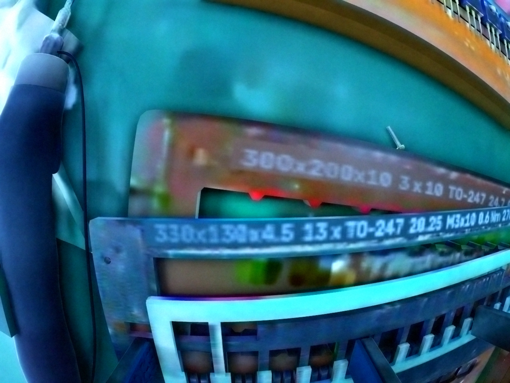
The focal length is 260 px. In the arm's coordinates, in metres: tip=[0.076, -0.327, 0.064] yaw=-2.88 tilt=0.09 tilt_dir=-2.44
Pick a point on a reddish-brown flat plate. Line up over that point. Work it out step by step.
Reddish-brown flat plate: at (172, 162)
Going straight down, the gripper lands at: (251, 345)
Gap right in the image ≈ -0.032 m
Gap up in the image ≈ 0.089 m
Image right, in the arm's axes = (cos(yaw), sin(yaw)) = (cos(-2.88), sin(-2.88)) = (-0.966, -0.259)
Image up, in the arm's axes = (-sin(yaw), cos(yaw)) = (0.259, -0.966)
Move = gap right · image right + gap up · image up = -0.032 · (-0.966, -0.259) + 0.089 · (0.259, -0.966) = (0.054, -0.078) m
Goal = tip + move = (0.076, -0.327) + (0.054, -0.078) = (0.130, -0.405) m
Length of the move = √(0.054² + (-0.078)²) = 0.095 m
Lined up before the move (within 0.02 m)? 0.095 ≥ 0.02, so no
